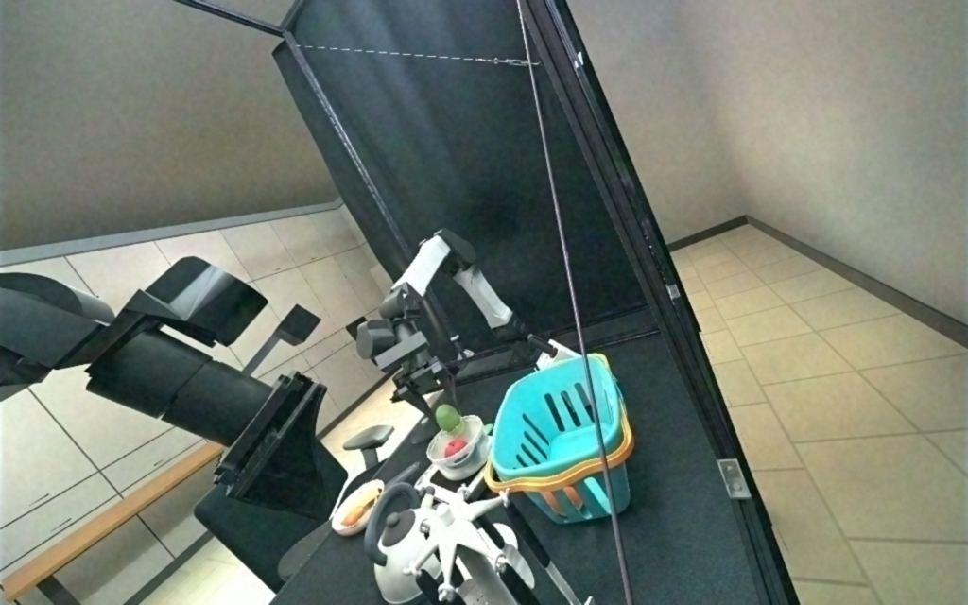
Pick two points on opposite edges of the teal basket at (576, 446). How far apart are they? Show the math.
True span ~ 23.2 cm
Edges: (526, 376), (552, 519)
Span in pixels = sqrt((552 - 526)**2 + (519 - 376)**2) = 145 px
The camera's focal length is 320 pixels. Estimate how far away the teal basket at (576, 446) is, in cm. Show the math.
Depth = focal length * true span / span in pixels = 320 * 23.2 / 145 = 51.2 cm
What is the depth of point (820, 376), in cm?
134.5
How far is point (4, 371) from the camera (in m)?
0.204
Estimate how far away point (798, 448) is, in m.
1.131
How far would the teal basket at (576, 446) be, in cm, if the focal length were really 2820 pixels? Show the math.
Depth = focal length * true span / span in pixels = 2820 * 23.2 / 145 = 451.2 cm
